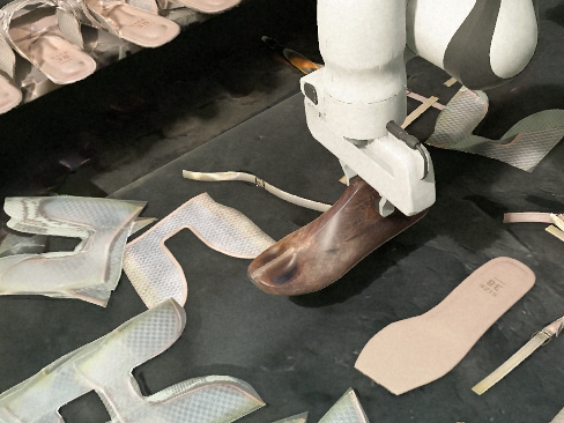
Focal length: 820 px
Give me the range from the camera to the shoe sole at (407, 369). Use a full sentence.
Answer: The shoe sole at (407, 369) sits 91.6 cm from the camera.
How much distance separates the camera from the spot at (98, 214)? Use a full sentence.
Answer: The depth at the spot at (98, 214) is 117.8 cm.
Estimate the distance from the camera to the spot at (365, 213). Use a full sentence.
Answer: The spot at (365, 213) lies at roughly 95.7 cm from the camera.
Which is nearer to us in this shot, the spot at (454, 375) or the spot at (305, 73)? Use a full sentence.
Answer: Between the spot at (454, 375) and the spot at (305, 73), the one more in the foreground is the spot at (454, 375).
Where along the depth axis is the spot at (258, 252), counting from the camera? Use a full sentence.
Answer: From where the picture was taken, the spot at (258, 252) is about 108.7 cm away.
